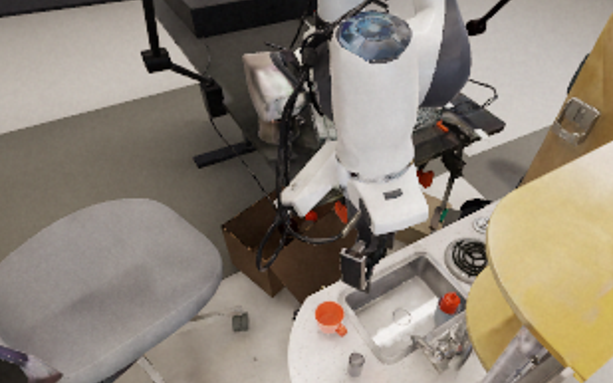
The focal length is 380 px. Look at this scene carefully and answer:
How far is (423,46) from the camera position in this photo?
41.9cm

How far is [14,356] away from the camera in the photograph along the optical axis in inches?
25.51

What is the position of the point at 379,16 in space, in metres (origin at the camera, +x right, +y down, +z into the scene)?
(0.071, -0.151, 0.362)

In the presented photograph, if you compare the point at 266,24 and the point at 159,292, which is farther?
the point at 266,24

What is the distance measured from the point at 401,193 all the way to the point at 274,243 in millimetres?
1243

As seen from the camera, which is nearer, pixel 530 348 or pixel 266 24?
pixel 530 348

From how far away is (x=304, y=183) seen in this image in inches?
18.65

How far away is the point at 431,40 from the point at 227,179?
1.562 m

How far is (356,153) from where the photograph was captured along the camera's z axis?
398mm

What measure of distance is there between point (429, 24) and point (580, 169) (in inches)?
9.36

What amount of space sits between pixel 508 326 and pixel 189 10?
1236 millimetres

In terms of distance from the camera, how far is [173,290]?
91.3 cm

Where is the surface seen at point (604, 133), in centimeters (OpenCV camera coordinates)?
(62.7, -11.6, 75.1)

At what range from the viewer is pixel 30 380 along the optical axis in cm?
70.1

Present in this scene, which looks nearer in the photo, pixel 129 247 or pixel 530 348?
pixel 530 348

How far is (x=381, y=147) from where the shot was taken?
1.254ft

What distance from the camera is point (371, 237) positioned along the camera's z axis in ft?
1.573
